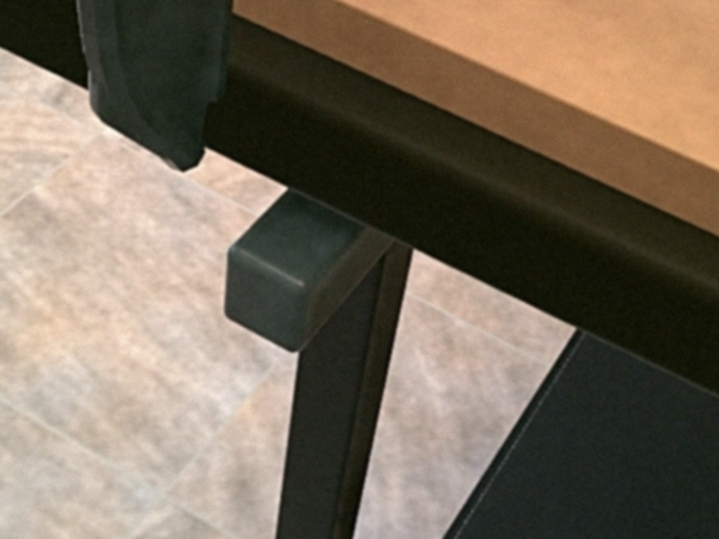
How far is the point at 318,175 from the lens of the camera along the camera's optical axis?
0.213 meters

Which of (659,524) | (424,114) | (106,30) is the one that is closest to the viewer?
(106,30)

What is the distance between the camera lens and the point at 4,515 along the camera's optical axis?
1.023m

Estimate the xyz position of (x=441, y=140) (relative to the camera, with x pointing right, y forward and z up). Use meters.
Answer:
(0.013, 0.201, 0.020)

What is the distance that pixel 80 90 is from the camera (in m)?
1.364

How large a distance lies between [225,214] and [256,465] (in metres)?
0.289

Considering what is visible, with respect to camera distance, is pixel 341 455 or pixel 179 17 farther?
pixel 341 455

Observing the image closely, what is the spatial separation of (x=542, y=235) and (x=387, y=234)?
2.9 cm

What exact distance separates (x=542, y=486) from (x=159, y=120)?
639 mm

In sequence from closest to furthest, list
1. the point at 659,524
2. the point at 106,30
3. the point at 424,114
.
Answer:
the point at 106,30, the point at 424,114, the point at 659,524

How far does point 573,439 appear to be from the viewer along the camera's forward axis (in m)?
0.832

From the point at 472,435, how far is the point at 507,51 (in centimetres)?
94.4

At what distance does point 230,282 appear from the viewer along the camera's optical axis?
0.717ft

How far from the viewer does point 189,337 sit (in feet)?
3.808

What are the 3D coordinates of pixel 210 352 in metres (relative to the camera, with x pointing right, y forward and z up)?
(-0.131, 1.152, -0.073)

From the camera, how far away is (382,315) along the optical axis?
413 mm

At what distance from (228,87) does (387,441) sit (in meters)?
0.915

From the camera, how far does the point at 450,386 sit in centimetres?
115.6

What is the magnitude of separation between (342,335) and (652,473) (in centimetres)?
45.9

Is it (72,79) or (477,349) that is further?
(477,349)

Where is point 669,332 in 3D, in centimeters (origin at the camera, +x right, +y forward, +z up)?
(4.7, 19.5, -1.0)

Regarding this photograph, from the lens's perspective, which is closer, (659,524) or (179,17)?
(179,17)

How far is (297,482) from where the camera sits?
0.488 metres
